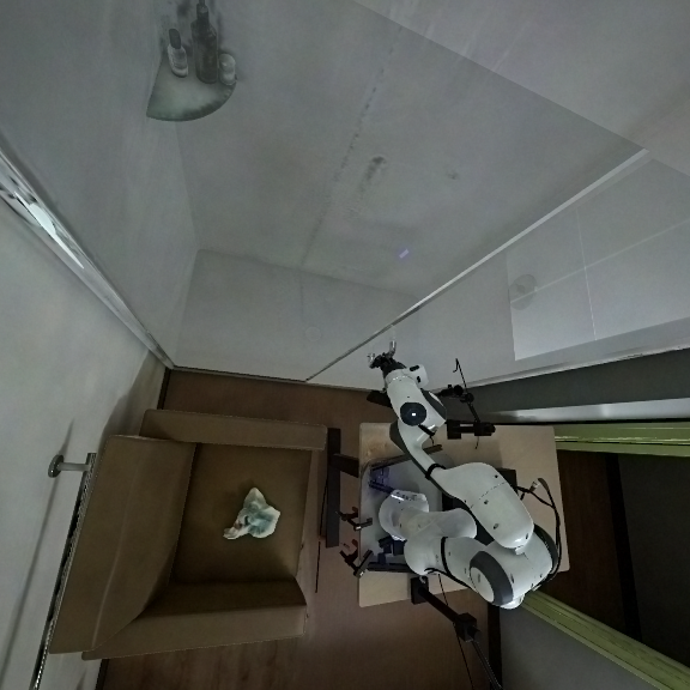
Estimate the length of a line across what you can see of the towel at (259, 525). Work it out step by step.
Actual size ≈ 16.7 cm
Opposite edges: (239, 512), (271, 533)
Size in the image = √((271 - 239)² + (533 - 512)²) = 38 px
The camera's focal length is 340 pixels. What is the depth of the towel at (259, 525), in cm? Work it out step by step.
Depth = focal length × actual size / size in the image = 340 × 16.7 / 38 = 149.4 cm
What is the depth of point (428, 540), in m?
1.012
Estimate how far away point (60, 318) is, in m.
0.723
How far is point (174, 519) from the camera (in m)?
1.315
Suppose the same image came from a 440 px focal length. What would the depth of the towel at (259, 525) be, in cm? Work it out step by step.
Depth = focal length × actual size / size in the image = 440 × 16.7 / 38 = 193.4 cm
